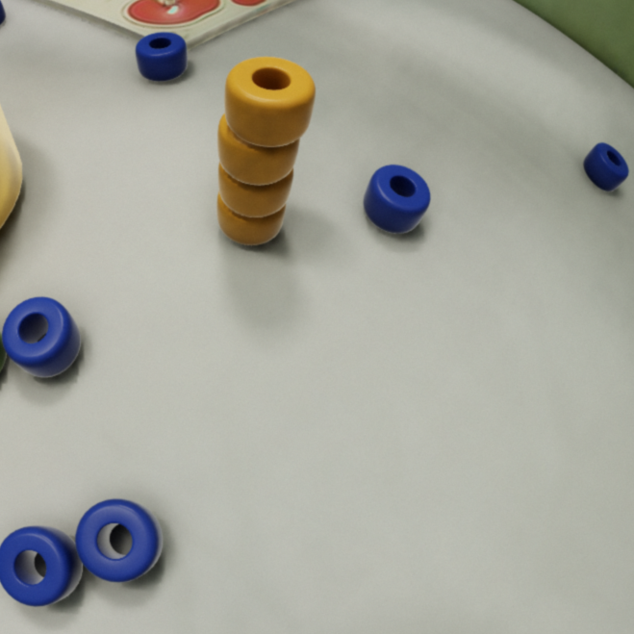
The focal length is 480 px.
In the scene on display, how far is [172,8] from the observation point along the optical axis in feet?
0.85

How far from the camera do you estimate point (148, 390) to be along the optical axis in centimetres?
16.7

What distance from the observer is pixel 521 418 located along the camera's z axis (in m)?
0.19

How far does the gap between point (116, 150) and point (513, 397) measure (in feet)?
0.70

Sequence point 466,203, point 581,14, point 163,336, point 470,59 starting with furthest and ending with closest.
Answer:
point 581,14 > point 470,59 > point 466,203 > point 163,336

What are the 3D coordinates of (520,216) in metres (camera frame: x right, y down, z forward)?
(0.110, -0.055, 0.240)

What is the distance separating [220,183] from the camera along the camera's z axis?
171 mm

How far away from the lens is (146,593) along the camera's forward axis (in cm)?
13.7

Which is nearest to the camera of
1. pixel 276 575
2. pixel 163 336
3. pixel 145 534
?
pixel 145 534

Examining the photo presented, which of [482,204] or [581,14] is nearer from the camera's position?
[482,204]

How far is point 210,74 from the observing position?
24.3 centimetres

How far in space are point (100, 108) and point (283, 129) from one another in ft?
0.46

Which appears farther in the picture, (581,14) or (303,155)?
(581,14)

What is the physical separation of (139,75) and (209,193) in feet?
0.33

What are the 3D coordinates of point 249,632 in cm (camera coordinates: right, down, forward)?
(-1.9, 10.8, 13.9)

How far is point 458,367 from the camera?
195mm

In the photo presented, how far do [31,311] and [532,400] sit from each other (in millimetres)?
206

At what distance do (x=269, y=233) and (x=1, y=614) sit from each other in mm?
182

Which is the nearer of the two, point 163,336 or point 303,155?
point 163,336

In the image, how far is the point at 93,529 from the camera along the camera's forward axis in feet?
0.41

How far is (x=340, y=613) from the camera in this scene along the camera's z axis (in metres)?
0.15

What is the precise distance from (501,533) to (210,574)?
11.6 centimetres

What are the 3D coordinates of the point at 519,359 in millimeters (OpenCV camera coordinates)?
(91, 16, 204)
